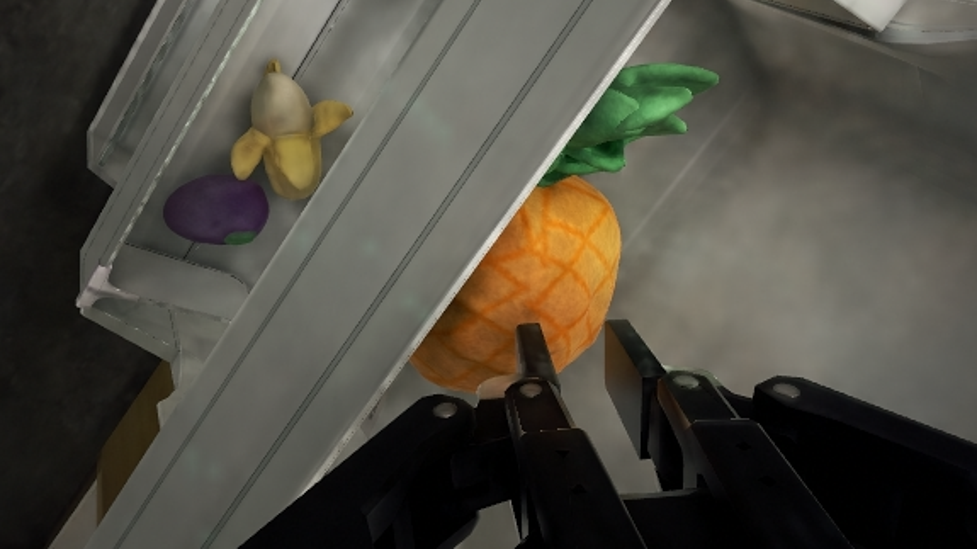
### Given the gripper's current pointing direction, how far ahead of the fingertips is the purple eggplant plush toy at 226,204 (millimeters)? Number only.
336

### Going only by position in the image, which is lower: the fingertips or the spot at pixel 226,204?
the fingertips

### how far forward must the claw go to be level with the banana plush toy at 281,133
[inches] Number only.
13.7

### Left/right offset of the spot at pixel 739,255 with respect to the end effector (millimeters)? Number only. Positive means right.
103

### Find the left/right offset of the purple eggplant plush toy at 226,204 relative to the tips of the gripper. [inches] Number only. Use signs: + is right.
-9.0

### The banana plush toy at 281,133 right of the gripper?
no

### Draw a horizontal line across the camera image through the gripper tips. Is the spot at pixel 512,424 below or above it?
below

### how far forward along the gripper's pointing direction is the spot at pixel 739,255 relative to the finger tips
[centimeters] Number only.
11.5

